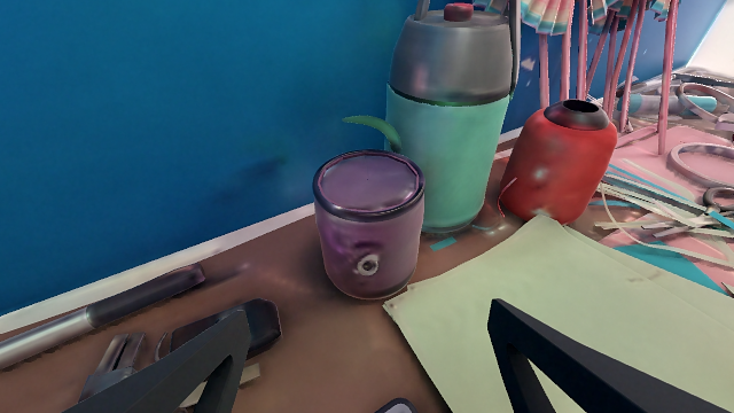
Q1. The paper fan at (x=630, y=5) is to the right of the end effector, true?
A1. Yes

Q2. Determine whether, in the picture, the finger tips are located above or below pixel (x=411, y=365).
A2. Above

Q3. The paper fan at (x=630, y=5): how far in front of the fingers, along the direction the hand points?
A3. ~25.9 cm

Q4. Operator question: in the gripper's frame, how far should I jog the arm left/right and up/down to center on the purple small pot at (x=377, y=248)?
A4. 0.6 cm right / 1.0 cm down

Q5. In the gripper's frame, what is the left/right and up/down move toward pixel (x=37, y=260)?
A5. 22.4 cm left / 3.4 cm down

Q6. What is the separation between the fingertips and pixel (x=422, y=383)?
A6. ~9.4 cm

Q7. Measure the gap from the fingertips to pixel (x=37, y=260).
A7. ~24.4 cm

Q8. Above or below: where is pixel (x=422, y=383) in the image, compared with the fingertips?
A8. Below

